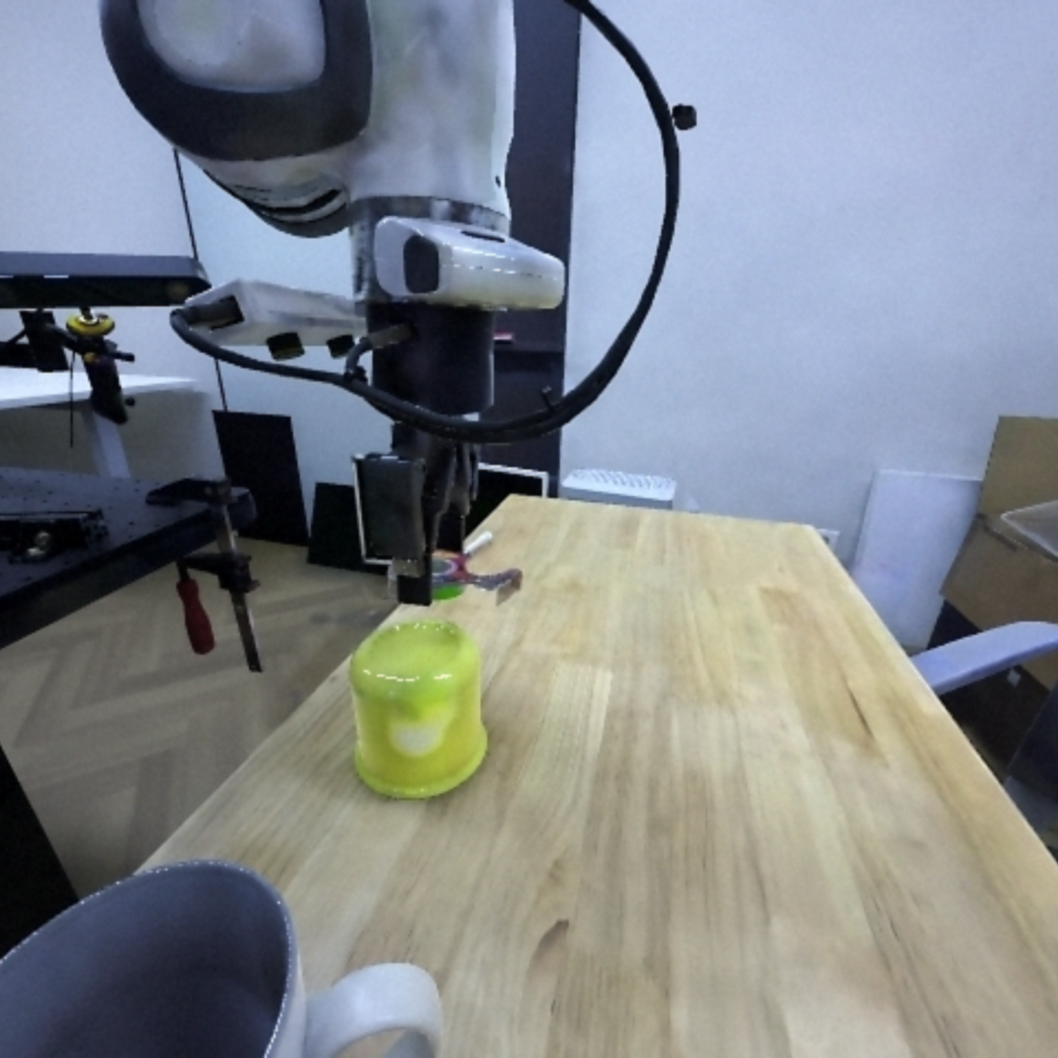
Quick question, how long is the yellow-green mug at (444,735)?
11.7 cm
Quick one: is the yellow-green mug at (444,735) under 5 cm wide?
no
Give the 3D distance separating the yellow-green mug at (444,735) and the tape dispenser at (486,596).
9.2 cm
